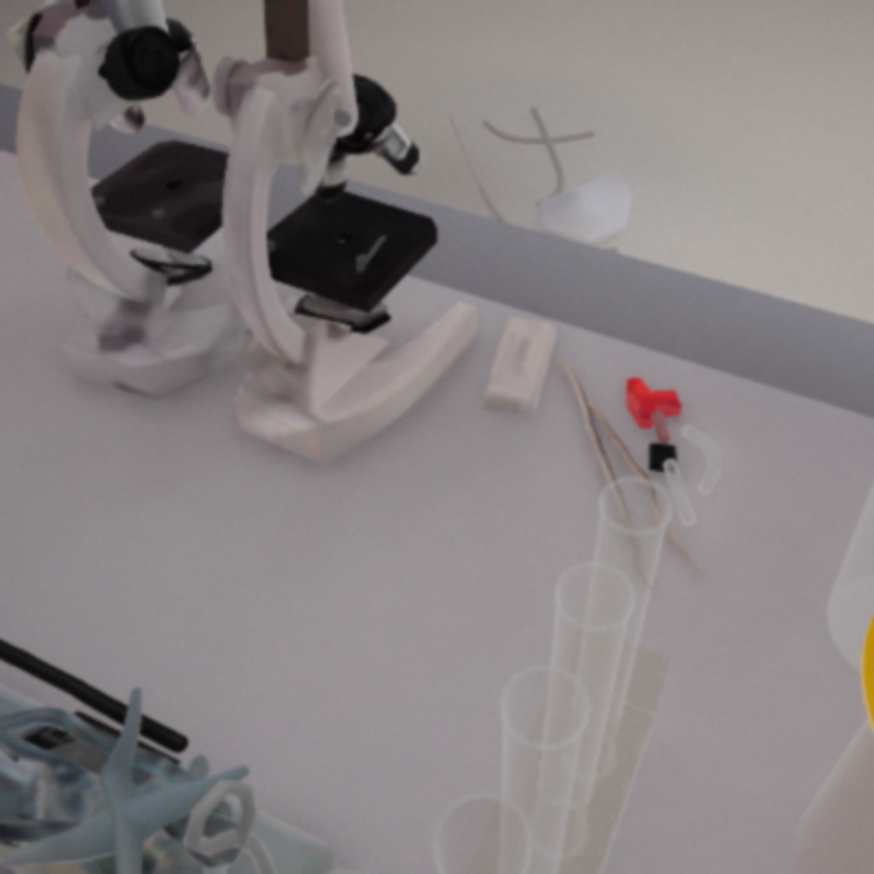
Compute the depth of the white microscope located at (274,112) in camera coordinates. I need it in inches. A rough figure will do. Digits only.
16
